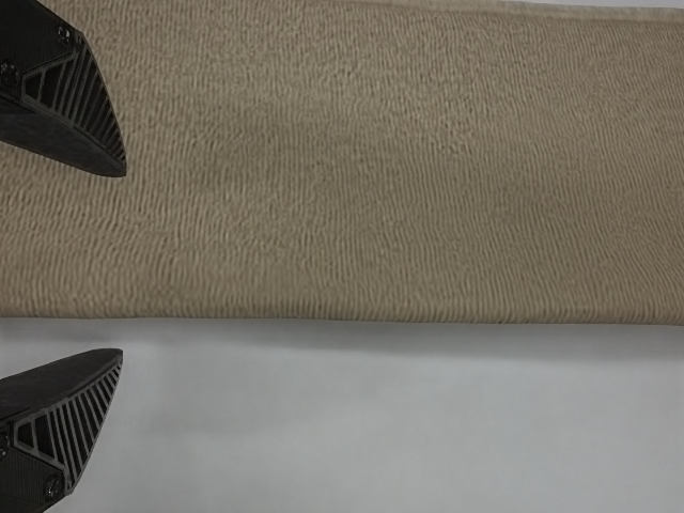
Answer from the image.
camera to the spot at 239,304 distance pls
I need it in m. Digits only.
0.206
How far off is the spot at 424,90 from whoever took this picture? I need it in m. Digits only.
0.256
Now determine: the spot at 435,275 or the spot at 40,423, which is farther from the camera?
spot at 435,275
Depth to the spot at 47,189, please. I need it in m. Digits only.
0.216
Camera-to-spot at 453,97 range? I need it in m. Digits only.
0.256
